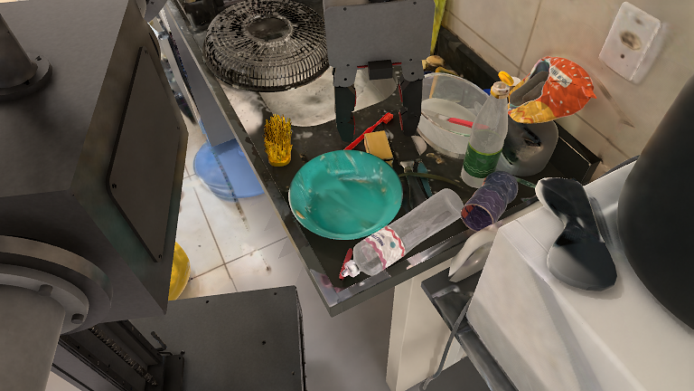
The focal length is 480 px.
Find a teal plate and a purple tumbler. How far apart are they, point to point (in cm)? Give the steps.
Teal plate: pixel (351, 205), depth: about 94.5 cm
Purple tumbler: pixel (481, 214), depth: about 91.2 cm
Gap across the image: about 24.7 cm
Depth gap = 94.5 - 91.2 = 3.3 cm
Straight-line distance = sqrt(gap across the image^2 + depth gap^2) = sqrt(24.7^2 + 3.3^2) = 24.9 cm
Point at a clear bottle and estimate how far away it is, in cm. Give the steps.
Location: (388, 240)
Edges: (357, 265), (459, 197)
Span in the image = sqrt((459 - 357)^2 + (265 - 197)^2) = 123 px
Real span: about 23.0 cm
Distance from the camera = focal length * real span / span in the image = 480 * 23.0 / 123 = 89.8 cm
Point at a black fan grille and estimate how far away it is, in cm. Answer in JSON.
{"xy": [273, 63], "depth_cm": 115.7}
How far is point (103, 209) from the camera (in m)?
0.444
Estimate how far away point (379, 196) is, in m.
0.957
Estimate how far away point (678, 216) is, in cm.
47.9
